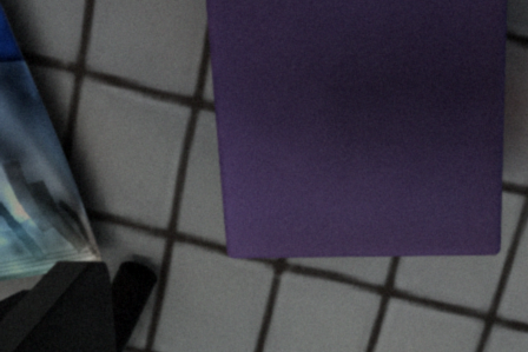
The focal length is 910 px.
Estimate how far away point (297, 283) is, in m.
0.312
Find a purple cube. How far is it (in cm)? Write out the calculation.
Location: (301, 88)
Opposite edges: (214, 110), (504, 106)
Size in the image = sqrt((504 - 214)^2 + (110 - 106)^2) = 290 px
Real size ≈ 7.0 cm
Distance from the camera = focal length * real size / size in the image = 910 * 7.0 / 290 = 22.0 cm
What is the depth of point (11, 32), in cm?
27.2
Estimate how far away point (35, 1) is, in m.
0.281
